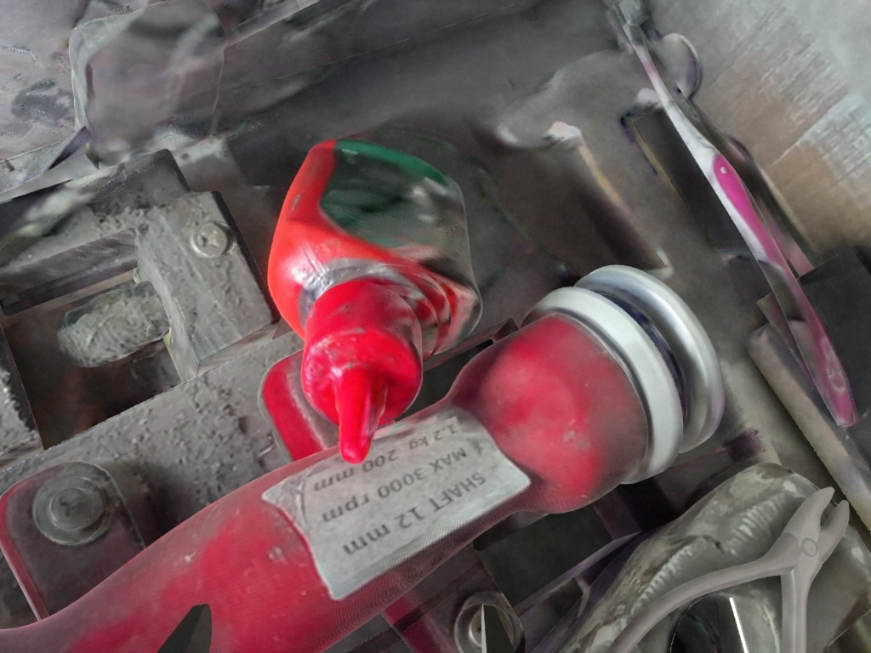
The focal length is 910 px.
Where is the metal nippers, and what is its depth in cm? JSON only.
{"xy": [799, 536], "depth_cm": 23.7}
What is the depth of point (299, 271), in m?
0.227
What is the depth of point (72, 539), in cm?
20.6
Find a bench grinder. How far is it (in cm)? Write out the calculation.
Pixel: (633, 288)
Edge pixels: (579, 279), (691, 449)
Apparent size = √((691 - 579)² + (449 - 279)²) = 204 px
Actual size ≈ 5.5 cm
Distance from the camera = focal length × actual size / apparent size = 910 × 5.5 / 204 = 24.5 cm
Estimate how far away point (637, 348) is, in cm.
22.0
